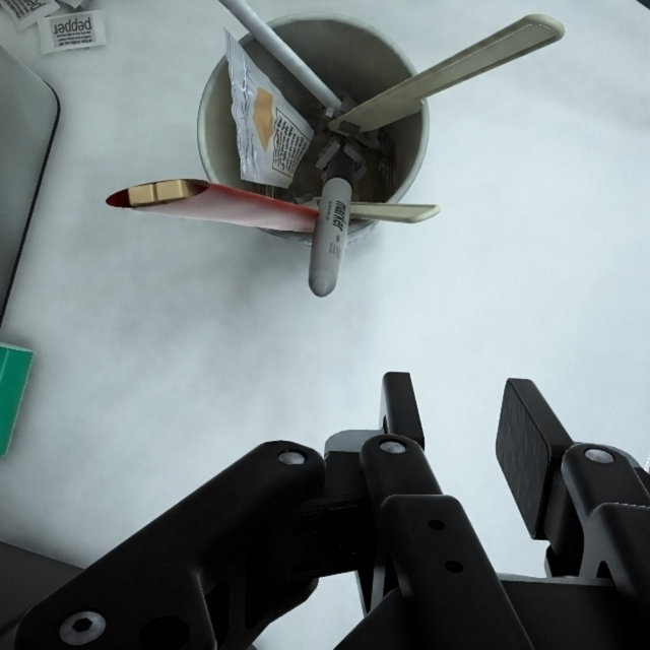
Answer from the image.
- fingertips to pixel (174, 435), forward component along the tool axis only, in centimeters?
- Around 17.8 centimeters.
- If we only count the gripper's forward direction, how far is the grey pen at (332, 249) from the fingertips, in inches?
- Around 2.1 inches.
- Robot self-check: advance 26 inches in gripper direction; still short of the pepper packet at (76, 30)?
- Nope.
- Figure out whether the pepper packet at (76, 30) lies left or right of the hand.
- Left.
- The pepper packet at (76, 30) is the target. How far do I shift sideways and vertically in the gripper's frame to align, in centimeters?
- 17.9 centimeters to the left / 10.8 centimeters up.
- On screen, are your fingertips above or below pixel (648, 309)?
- Below.
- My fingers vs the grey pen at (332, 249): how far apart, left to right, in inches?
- 1.2 inches to the left.
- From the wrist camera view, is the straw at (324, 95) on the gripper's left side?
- Yep.
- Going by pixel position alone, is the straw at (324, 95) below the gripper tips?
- Nope.
